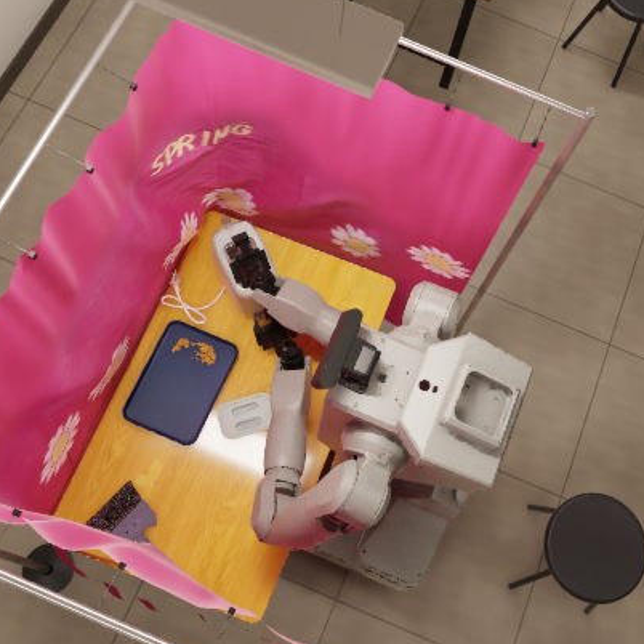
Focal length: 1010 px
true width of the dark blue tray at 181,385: 0.2 m
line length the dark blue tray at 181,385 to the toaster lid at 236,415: 0.2 m
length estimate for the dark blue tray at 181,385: 0.3 m
